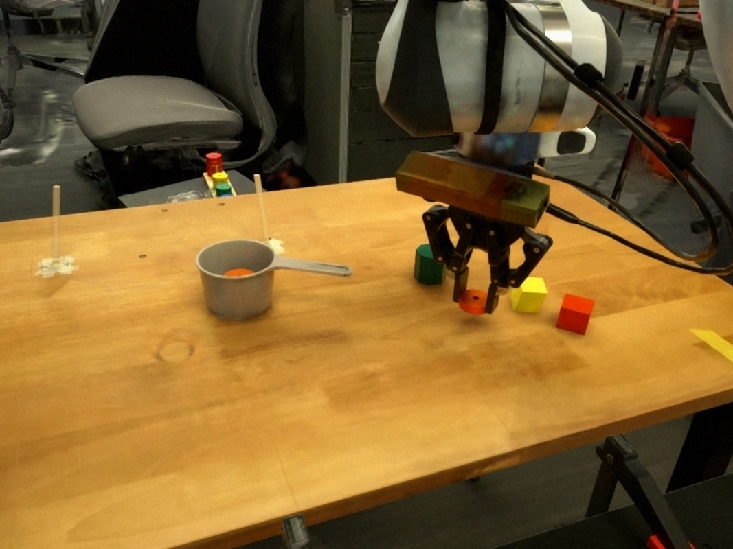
Prompt: distance camera the yellow block at (x=533, y=289)
Response: Its depth is about 759 mm.

Prompt: Given 400 mm, is the gray pot at (x=233, y=293) nearer the camera than that? Reply YES or NO.
Response: NO

Prompt: Determine the distance from the yellow block at (x=533, y=289) to the gray pot at (x=233, y=293).
Response: 332 mm or so.

Prompt: Compare point (x=356, y=189) with the peg at (x=55, y=216): which one is closer to the camera?
Response: The peg at (x=55, y=216) is the nearer one.

Prompt: Find the depth of the red block at (x=577, y=323).
Response: It's roughly 730 mm from the lens.

